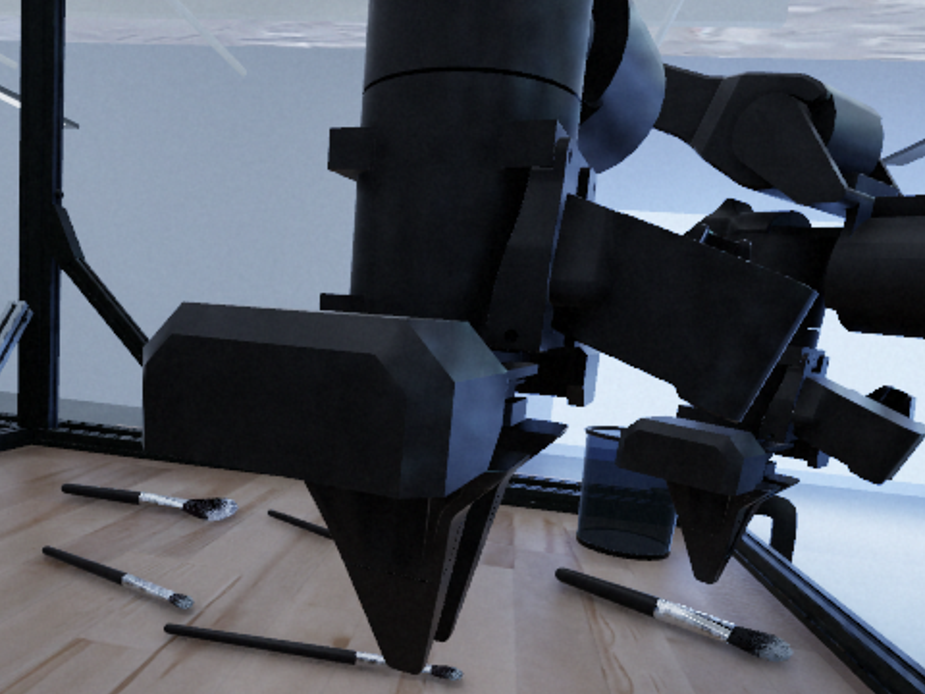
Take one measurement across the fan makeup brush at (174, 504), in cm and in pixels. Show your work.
Real span ≈ 13.3 cm
Opposite edges: (83, 496), (236, 510)
Apparent span = √((236 - 83)² + (510 - 496)²) = 154 px
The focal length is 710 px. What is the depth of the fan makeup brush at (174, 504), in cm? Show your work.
Distance = focal length · real span / apparent span = 710 · 13.3 / 154 = 61.3 cm
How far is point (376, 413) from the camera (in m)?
0.110
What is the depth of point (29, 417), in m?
0.813
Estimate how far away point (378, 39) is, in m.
0.174
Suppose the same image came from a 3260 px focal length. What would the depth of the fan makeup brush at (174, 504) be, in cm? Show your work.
Distance = focal length · real span / apparent span = 3260 · 13.3 / 154 = 281.5 cm
